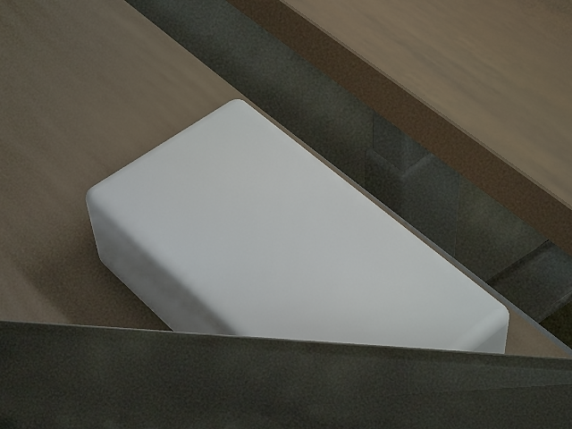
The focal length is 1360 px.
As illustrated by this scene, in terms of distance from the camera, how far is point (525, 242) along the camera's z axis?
1563 millimetres

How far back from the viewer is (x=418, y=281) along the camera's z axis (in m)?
0.456

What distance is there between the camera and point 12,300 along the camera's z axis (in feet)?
1.675

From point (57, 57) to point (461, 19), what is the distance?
180 mm

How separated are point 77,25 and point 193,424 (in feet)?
1.013

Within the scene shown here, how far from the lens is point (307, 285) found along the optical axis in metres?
0.457

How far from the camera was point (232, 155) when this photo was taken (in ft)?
1.634

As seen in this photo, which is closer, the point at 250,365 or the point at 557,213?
the point at 250,365

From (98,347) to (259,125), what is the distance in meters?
0.167

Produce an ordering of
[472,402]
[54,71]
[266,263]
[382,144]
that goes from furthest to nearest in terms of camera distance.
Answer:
[382,144]
[54,71]
[266,263]
[472,402]

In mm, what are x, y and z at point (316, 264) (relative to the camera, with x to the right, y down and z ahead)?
(11, 17, 463)

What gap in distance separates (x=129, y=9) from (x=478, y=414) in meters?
0.325

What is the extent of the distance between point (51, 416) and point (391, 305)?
14.3cm

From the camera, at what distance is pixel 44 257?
1.719 feet

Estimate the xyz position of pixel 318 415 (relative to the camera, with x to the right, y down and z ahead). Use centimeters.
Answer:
(0.9, 5.2, 35.4)

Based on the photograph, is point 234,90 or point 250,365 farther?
point 234,90

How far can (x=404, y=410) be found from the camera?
357mm

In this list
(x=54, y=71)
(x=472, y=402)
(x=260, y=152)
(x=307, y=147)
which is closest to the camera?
(x=472, y=402)

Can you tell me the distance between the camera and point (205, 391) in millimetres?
357

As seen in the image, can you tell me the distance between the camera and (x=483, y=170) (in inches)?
20.10

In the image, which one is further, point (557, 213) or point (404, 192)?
point (404, 192)

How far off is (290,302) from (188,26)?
1.762 feet

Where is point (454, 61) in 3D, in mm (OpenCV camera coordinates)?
(66, -60, 532)
